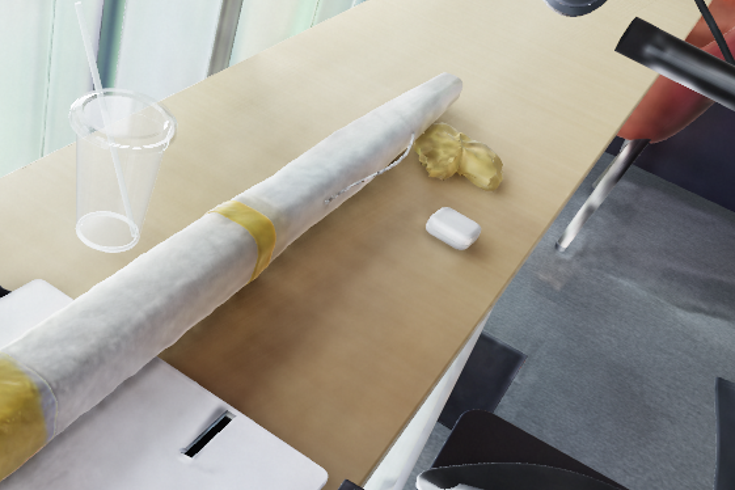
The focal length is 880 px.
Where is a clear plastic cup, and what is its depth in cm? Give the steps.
Location: (113, 212)
Edges: (76, 190), (149, 203)
Size in the image = sqrt((149 - 76)^2 + (203 - 190)^2) = 74 px
Real size ≈ 6.6 cm
Depth = focal length * real size / size in the image = 880 * 6.6 / 74 = 78.5 cm
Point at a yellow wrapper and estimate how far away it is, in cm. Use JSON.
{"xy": [442, 155], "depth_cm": 106.7}
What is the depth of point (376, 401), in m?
0.747
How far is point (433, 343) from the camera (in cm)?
82.3
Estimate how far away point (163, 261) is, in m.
0.700
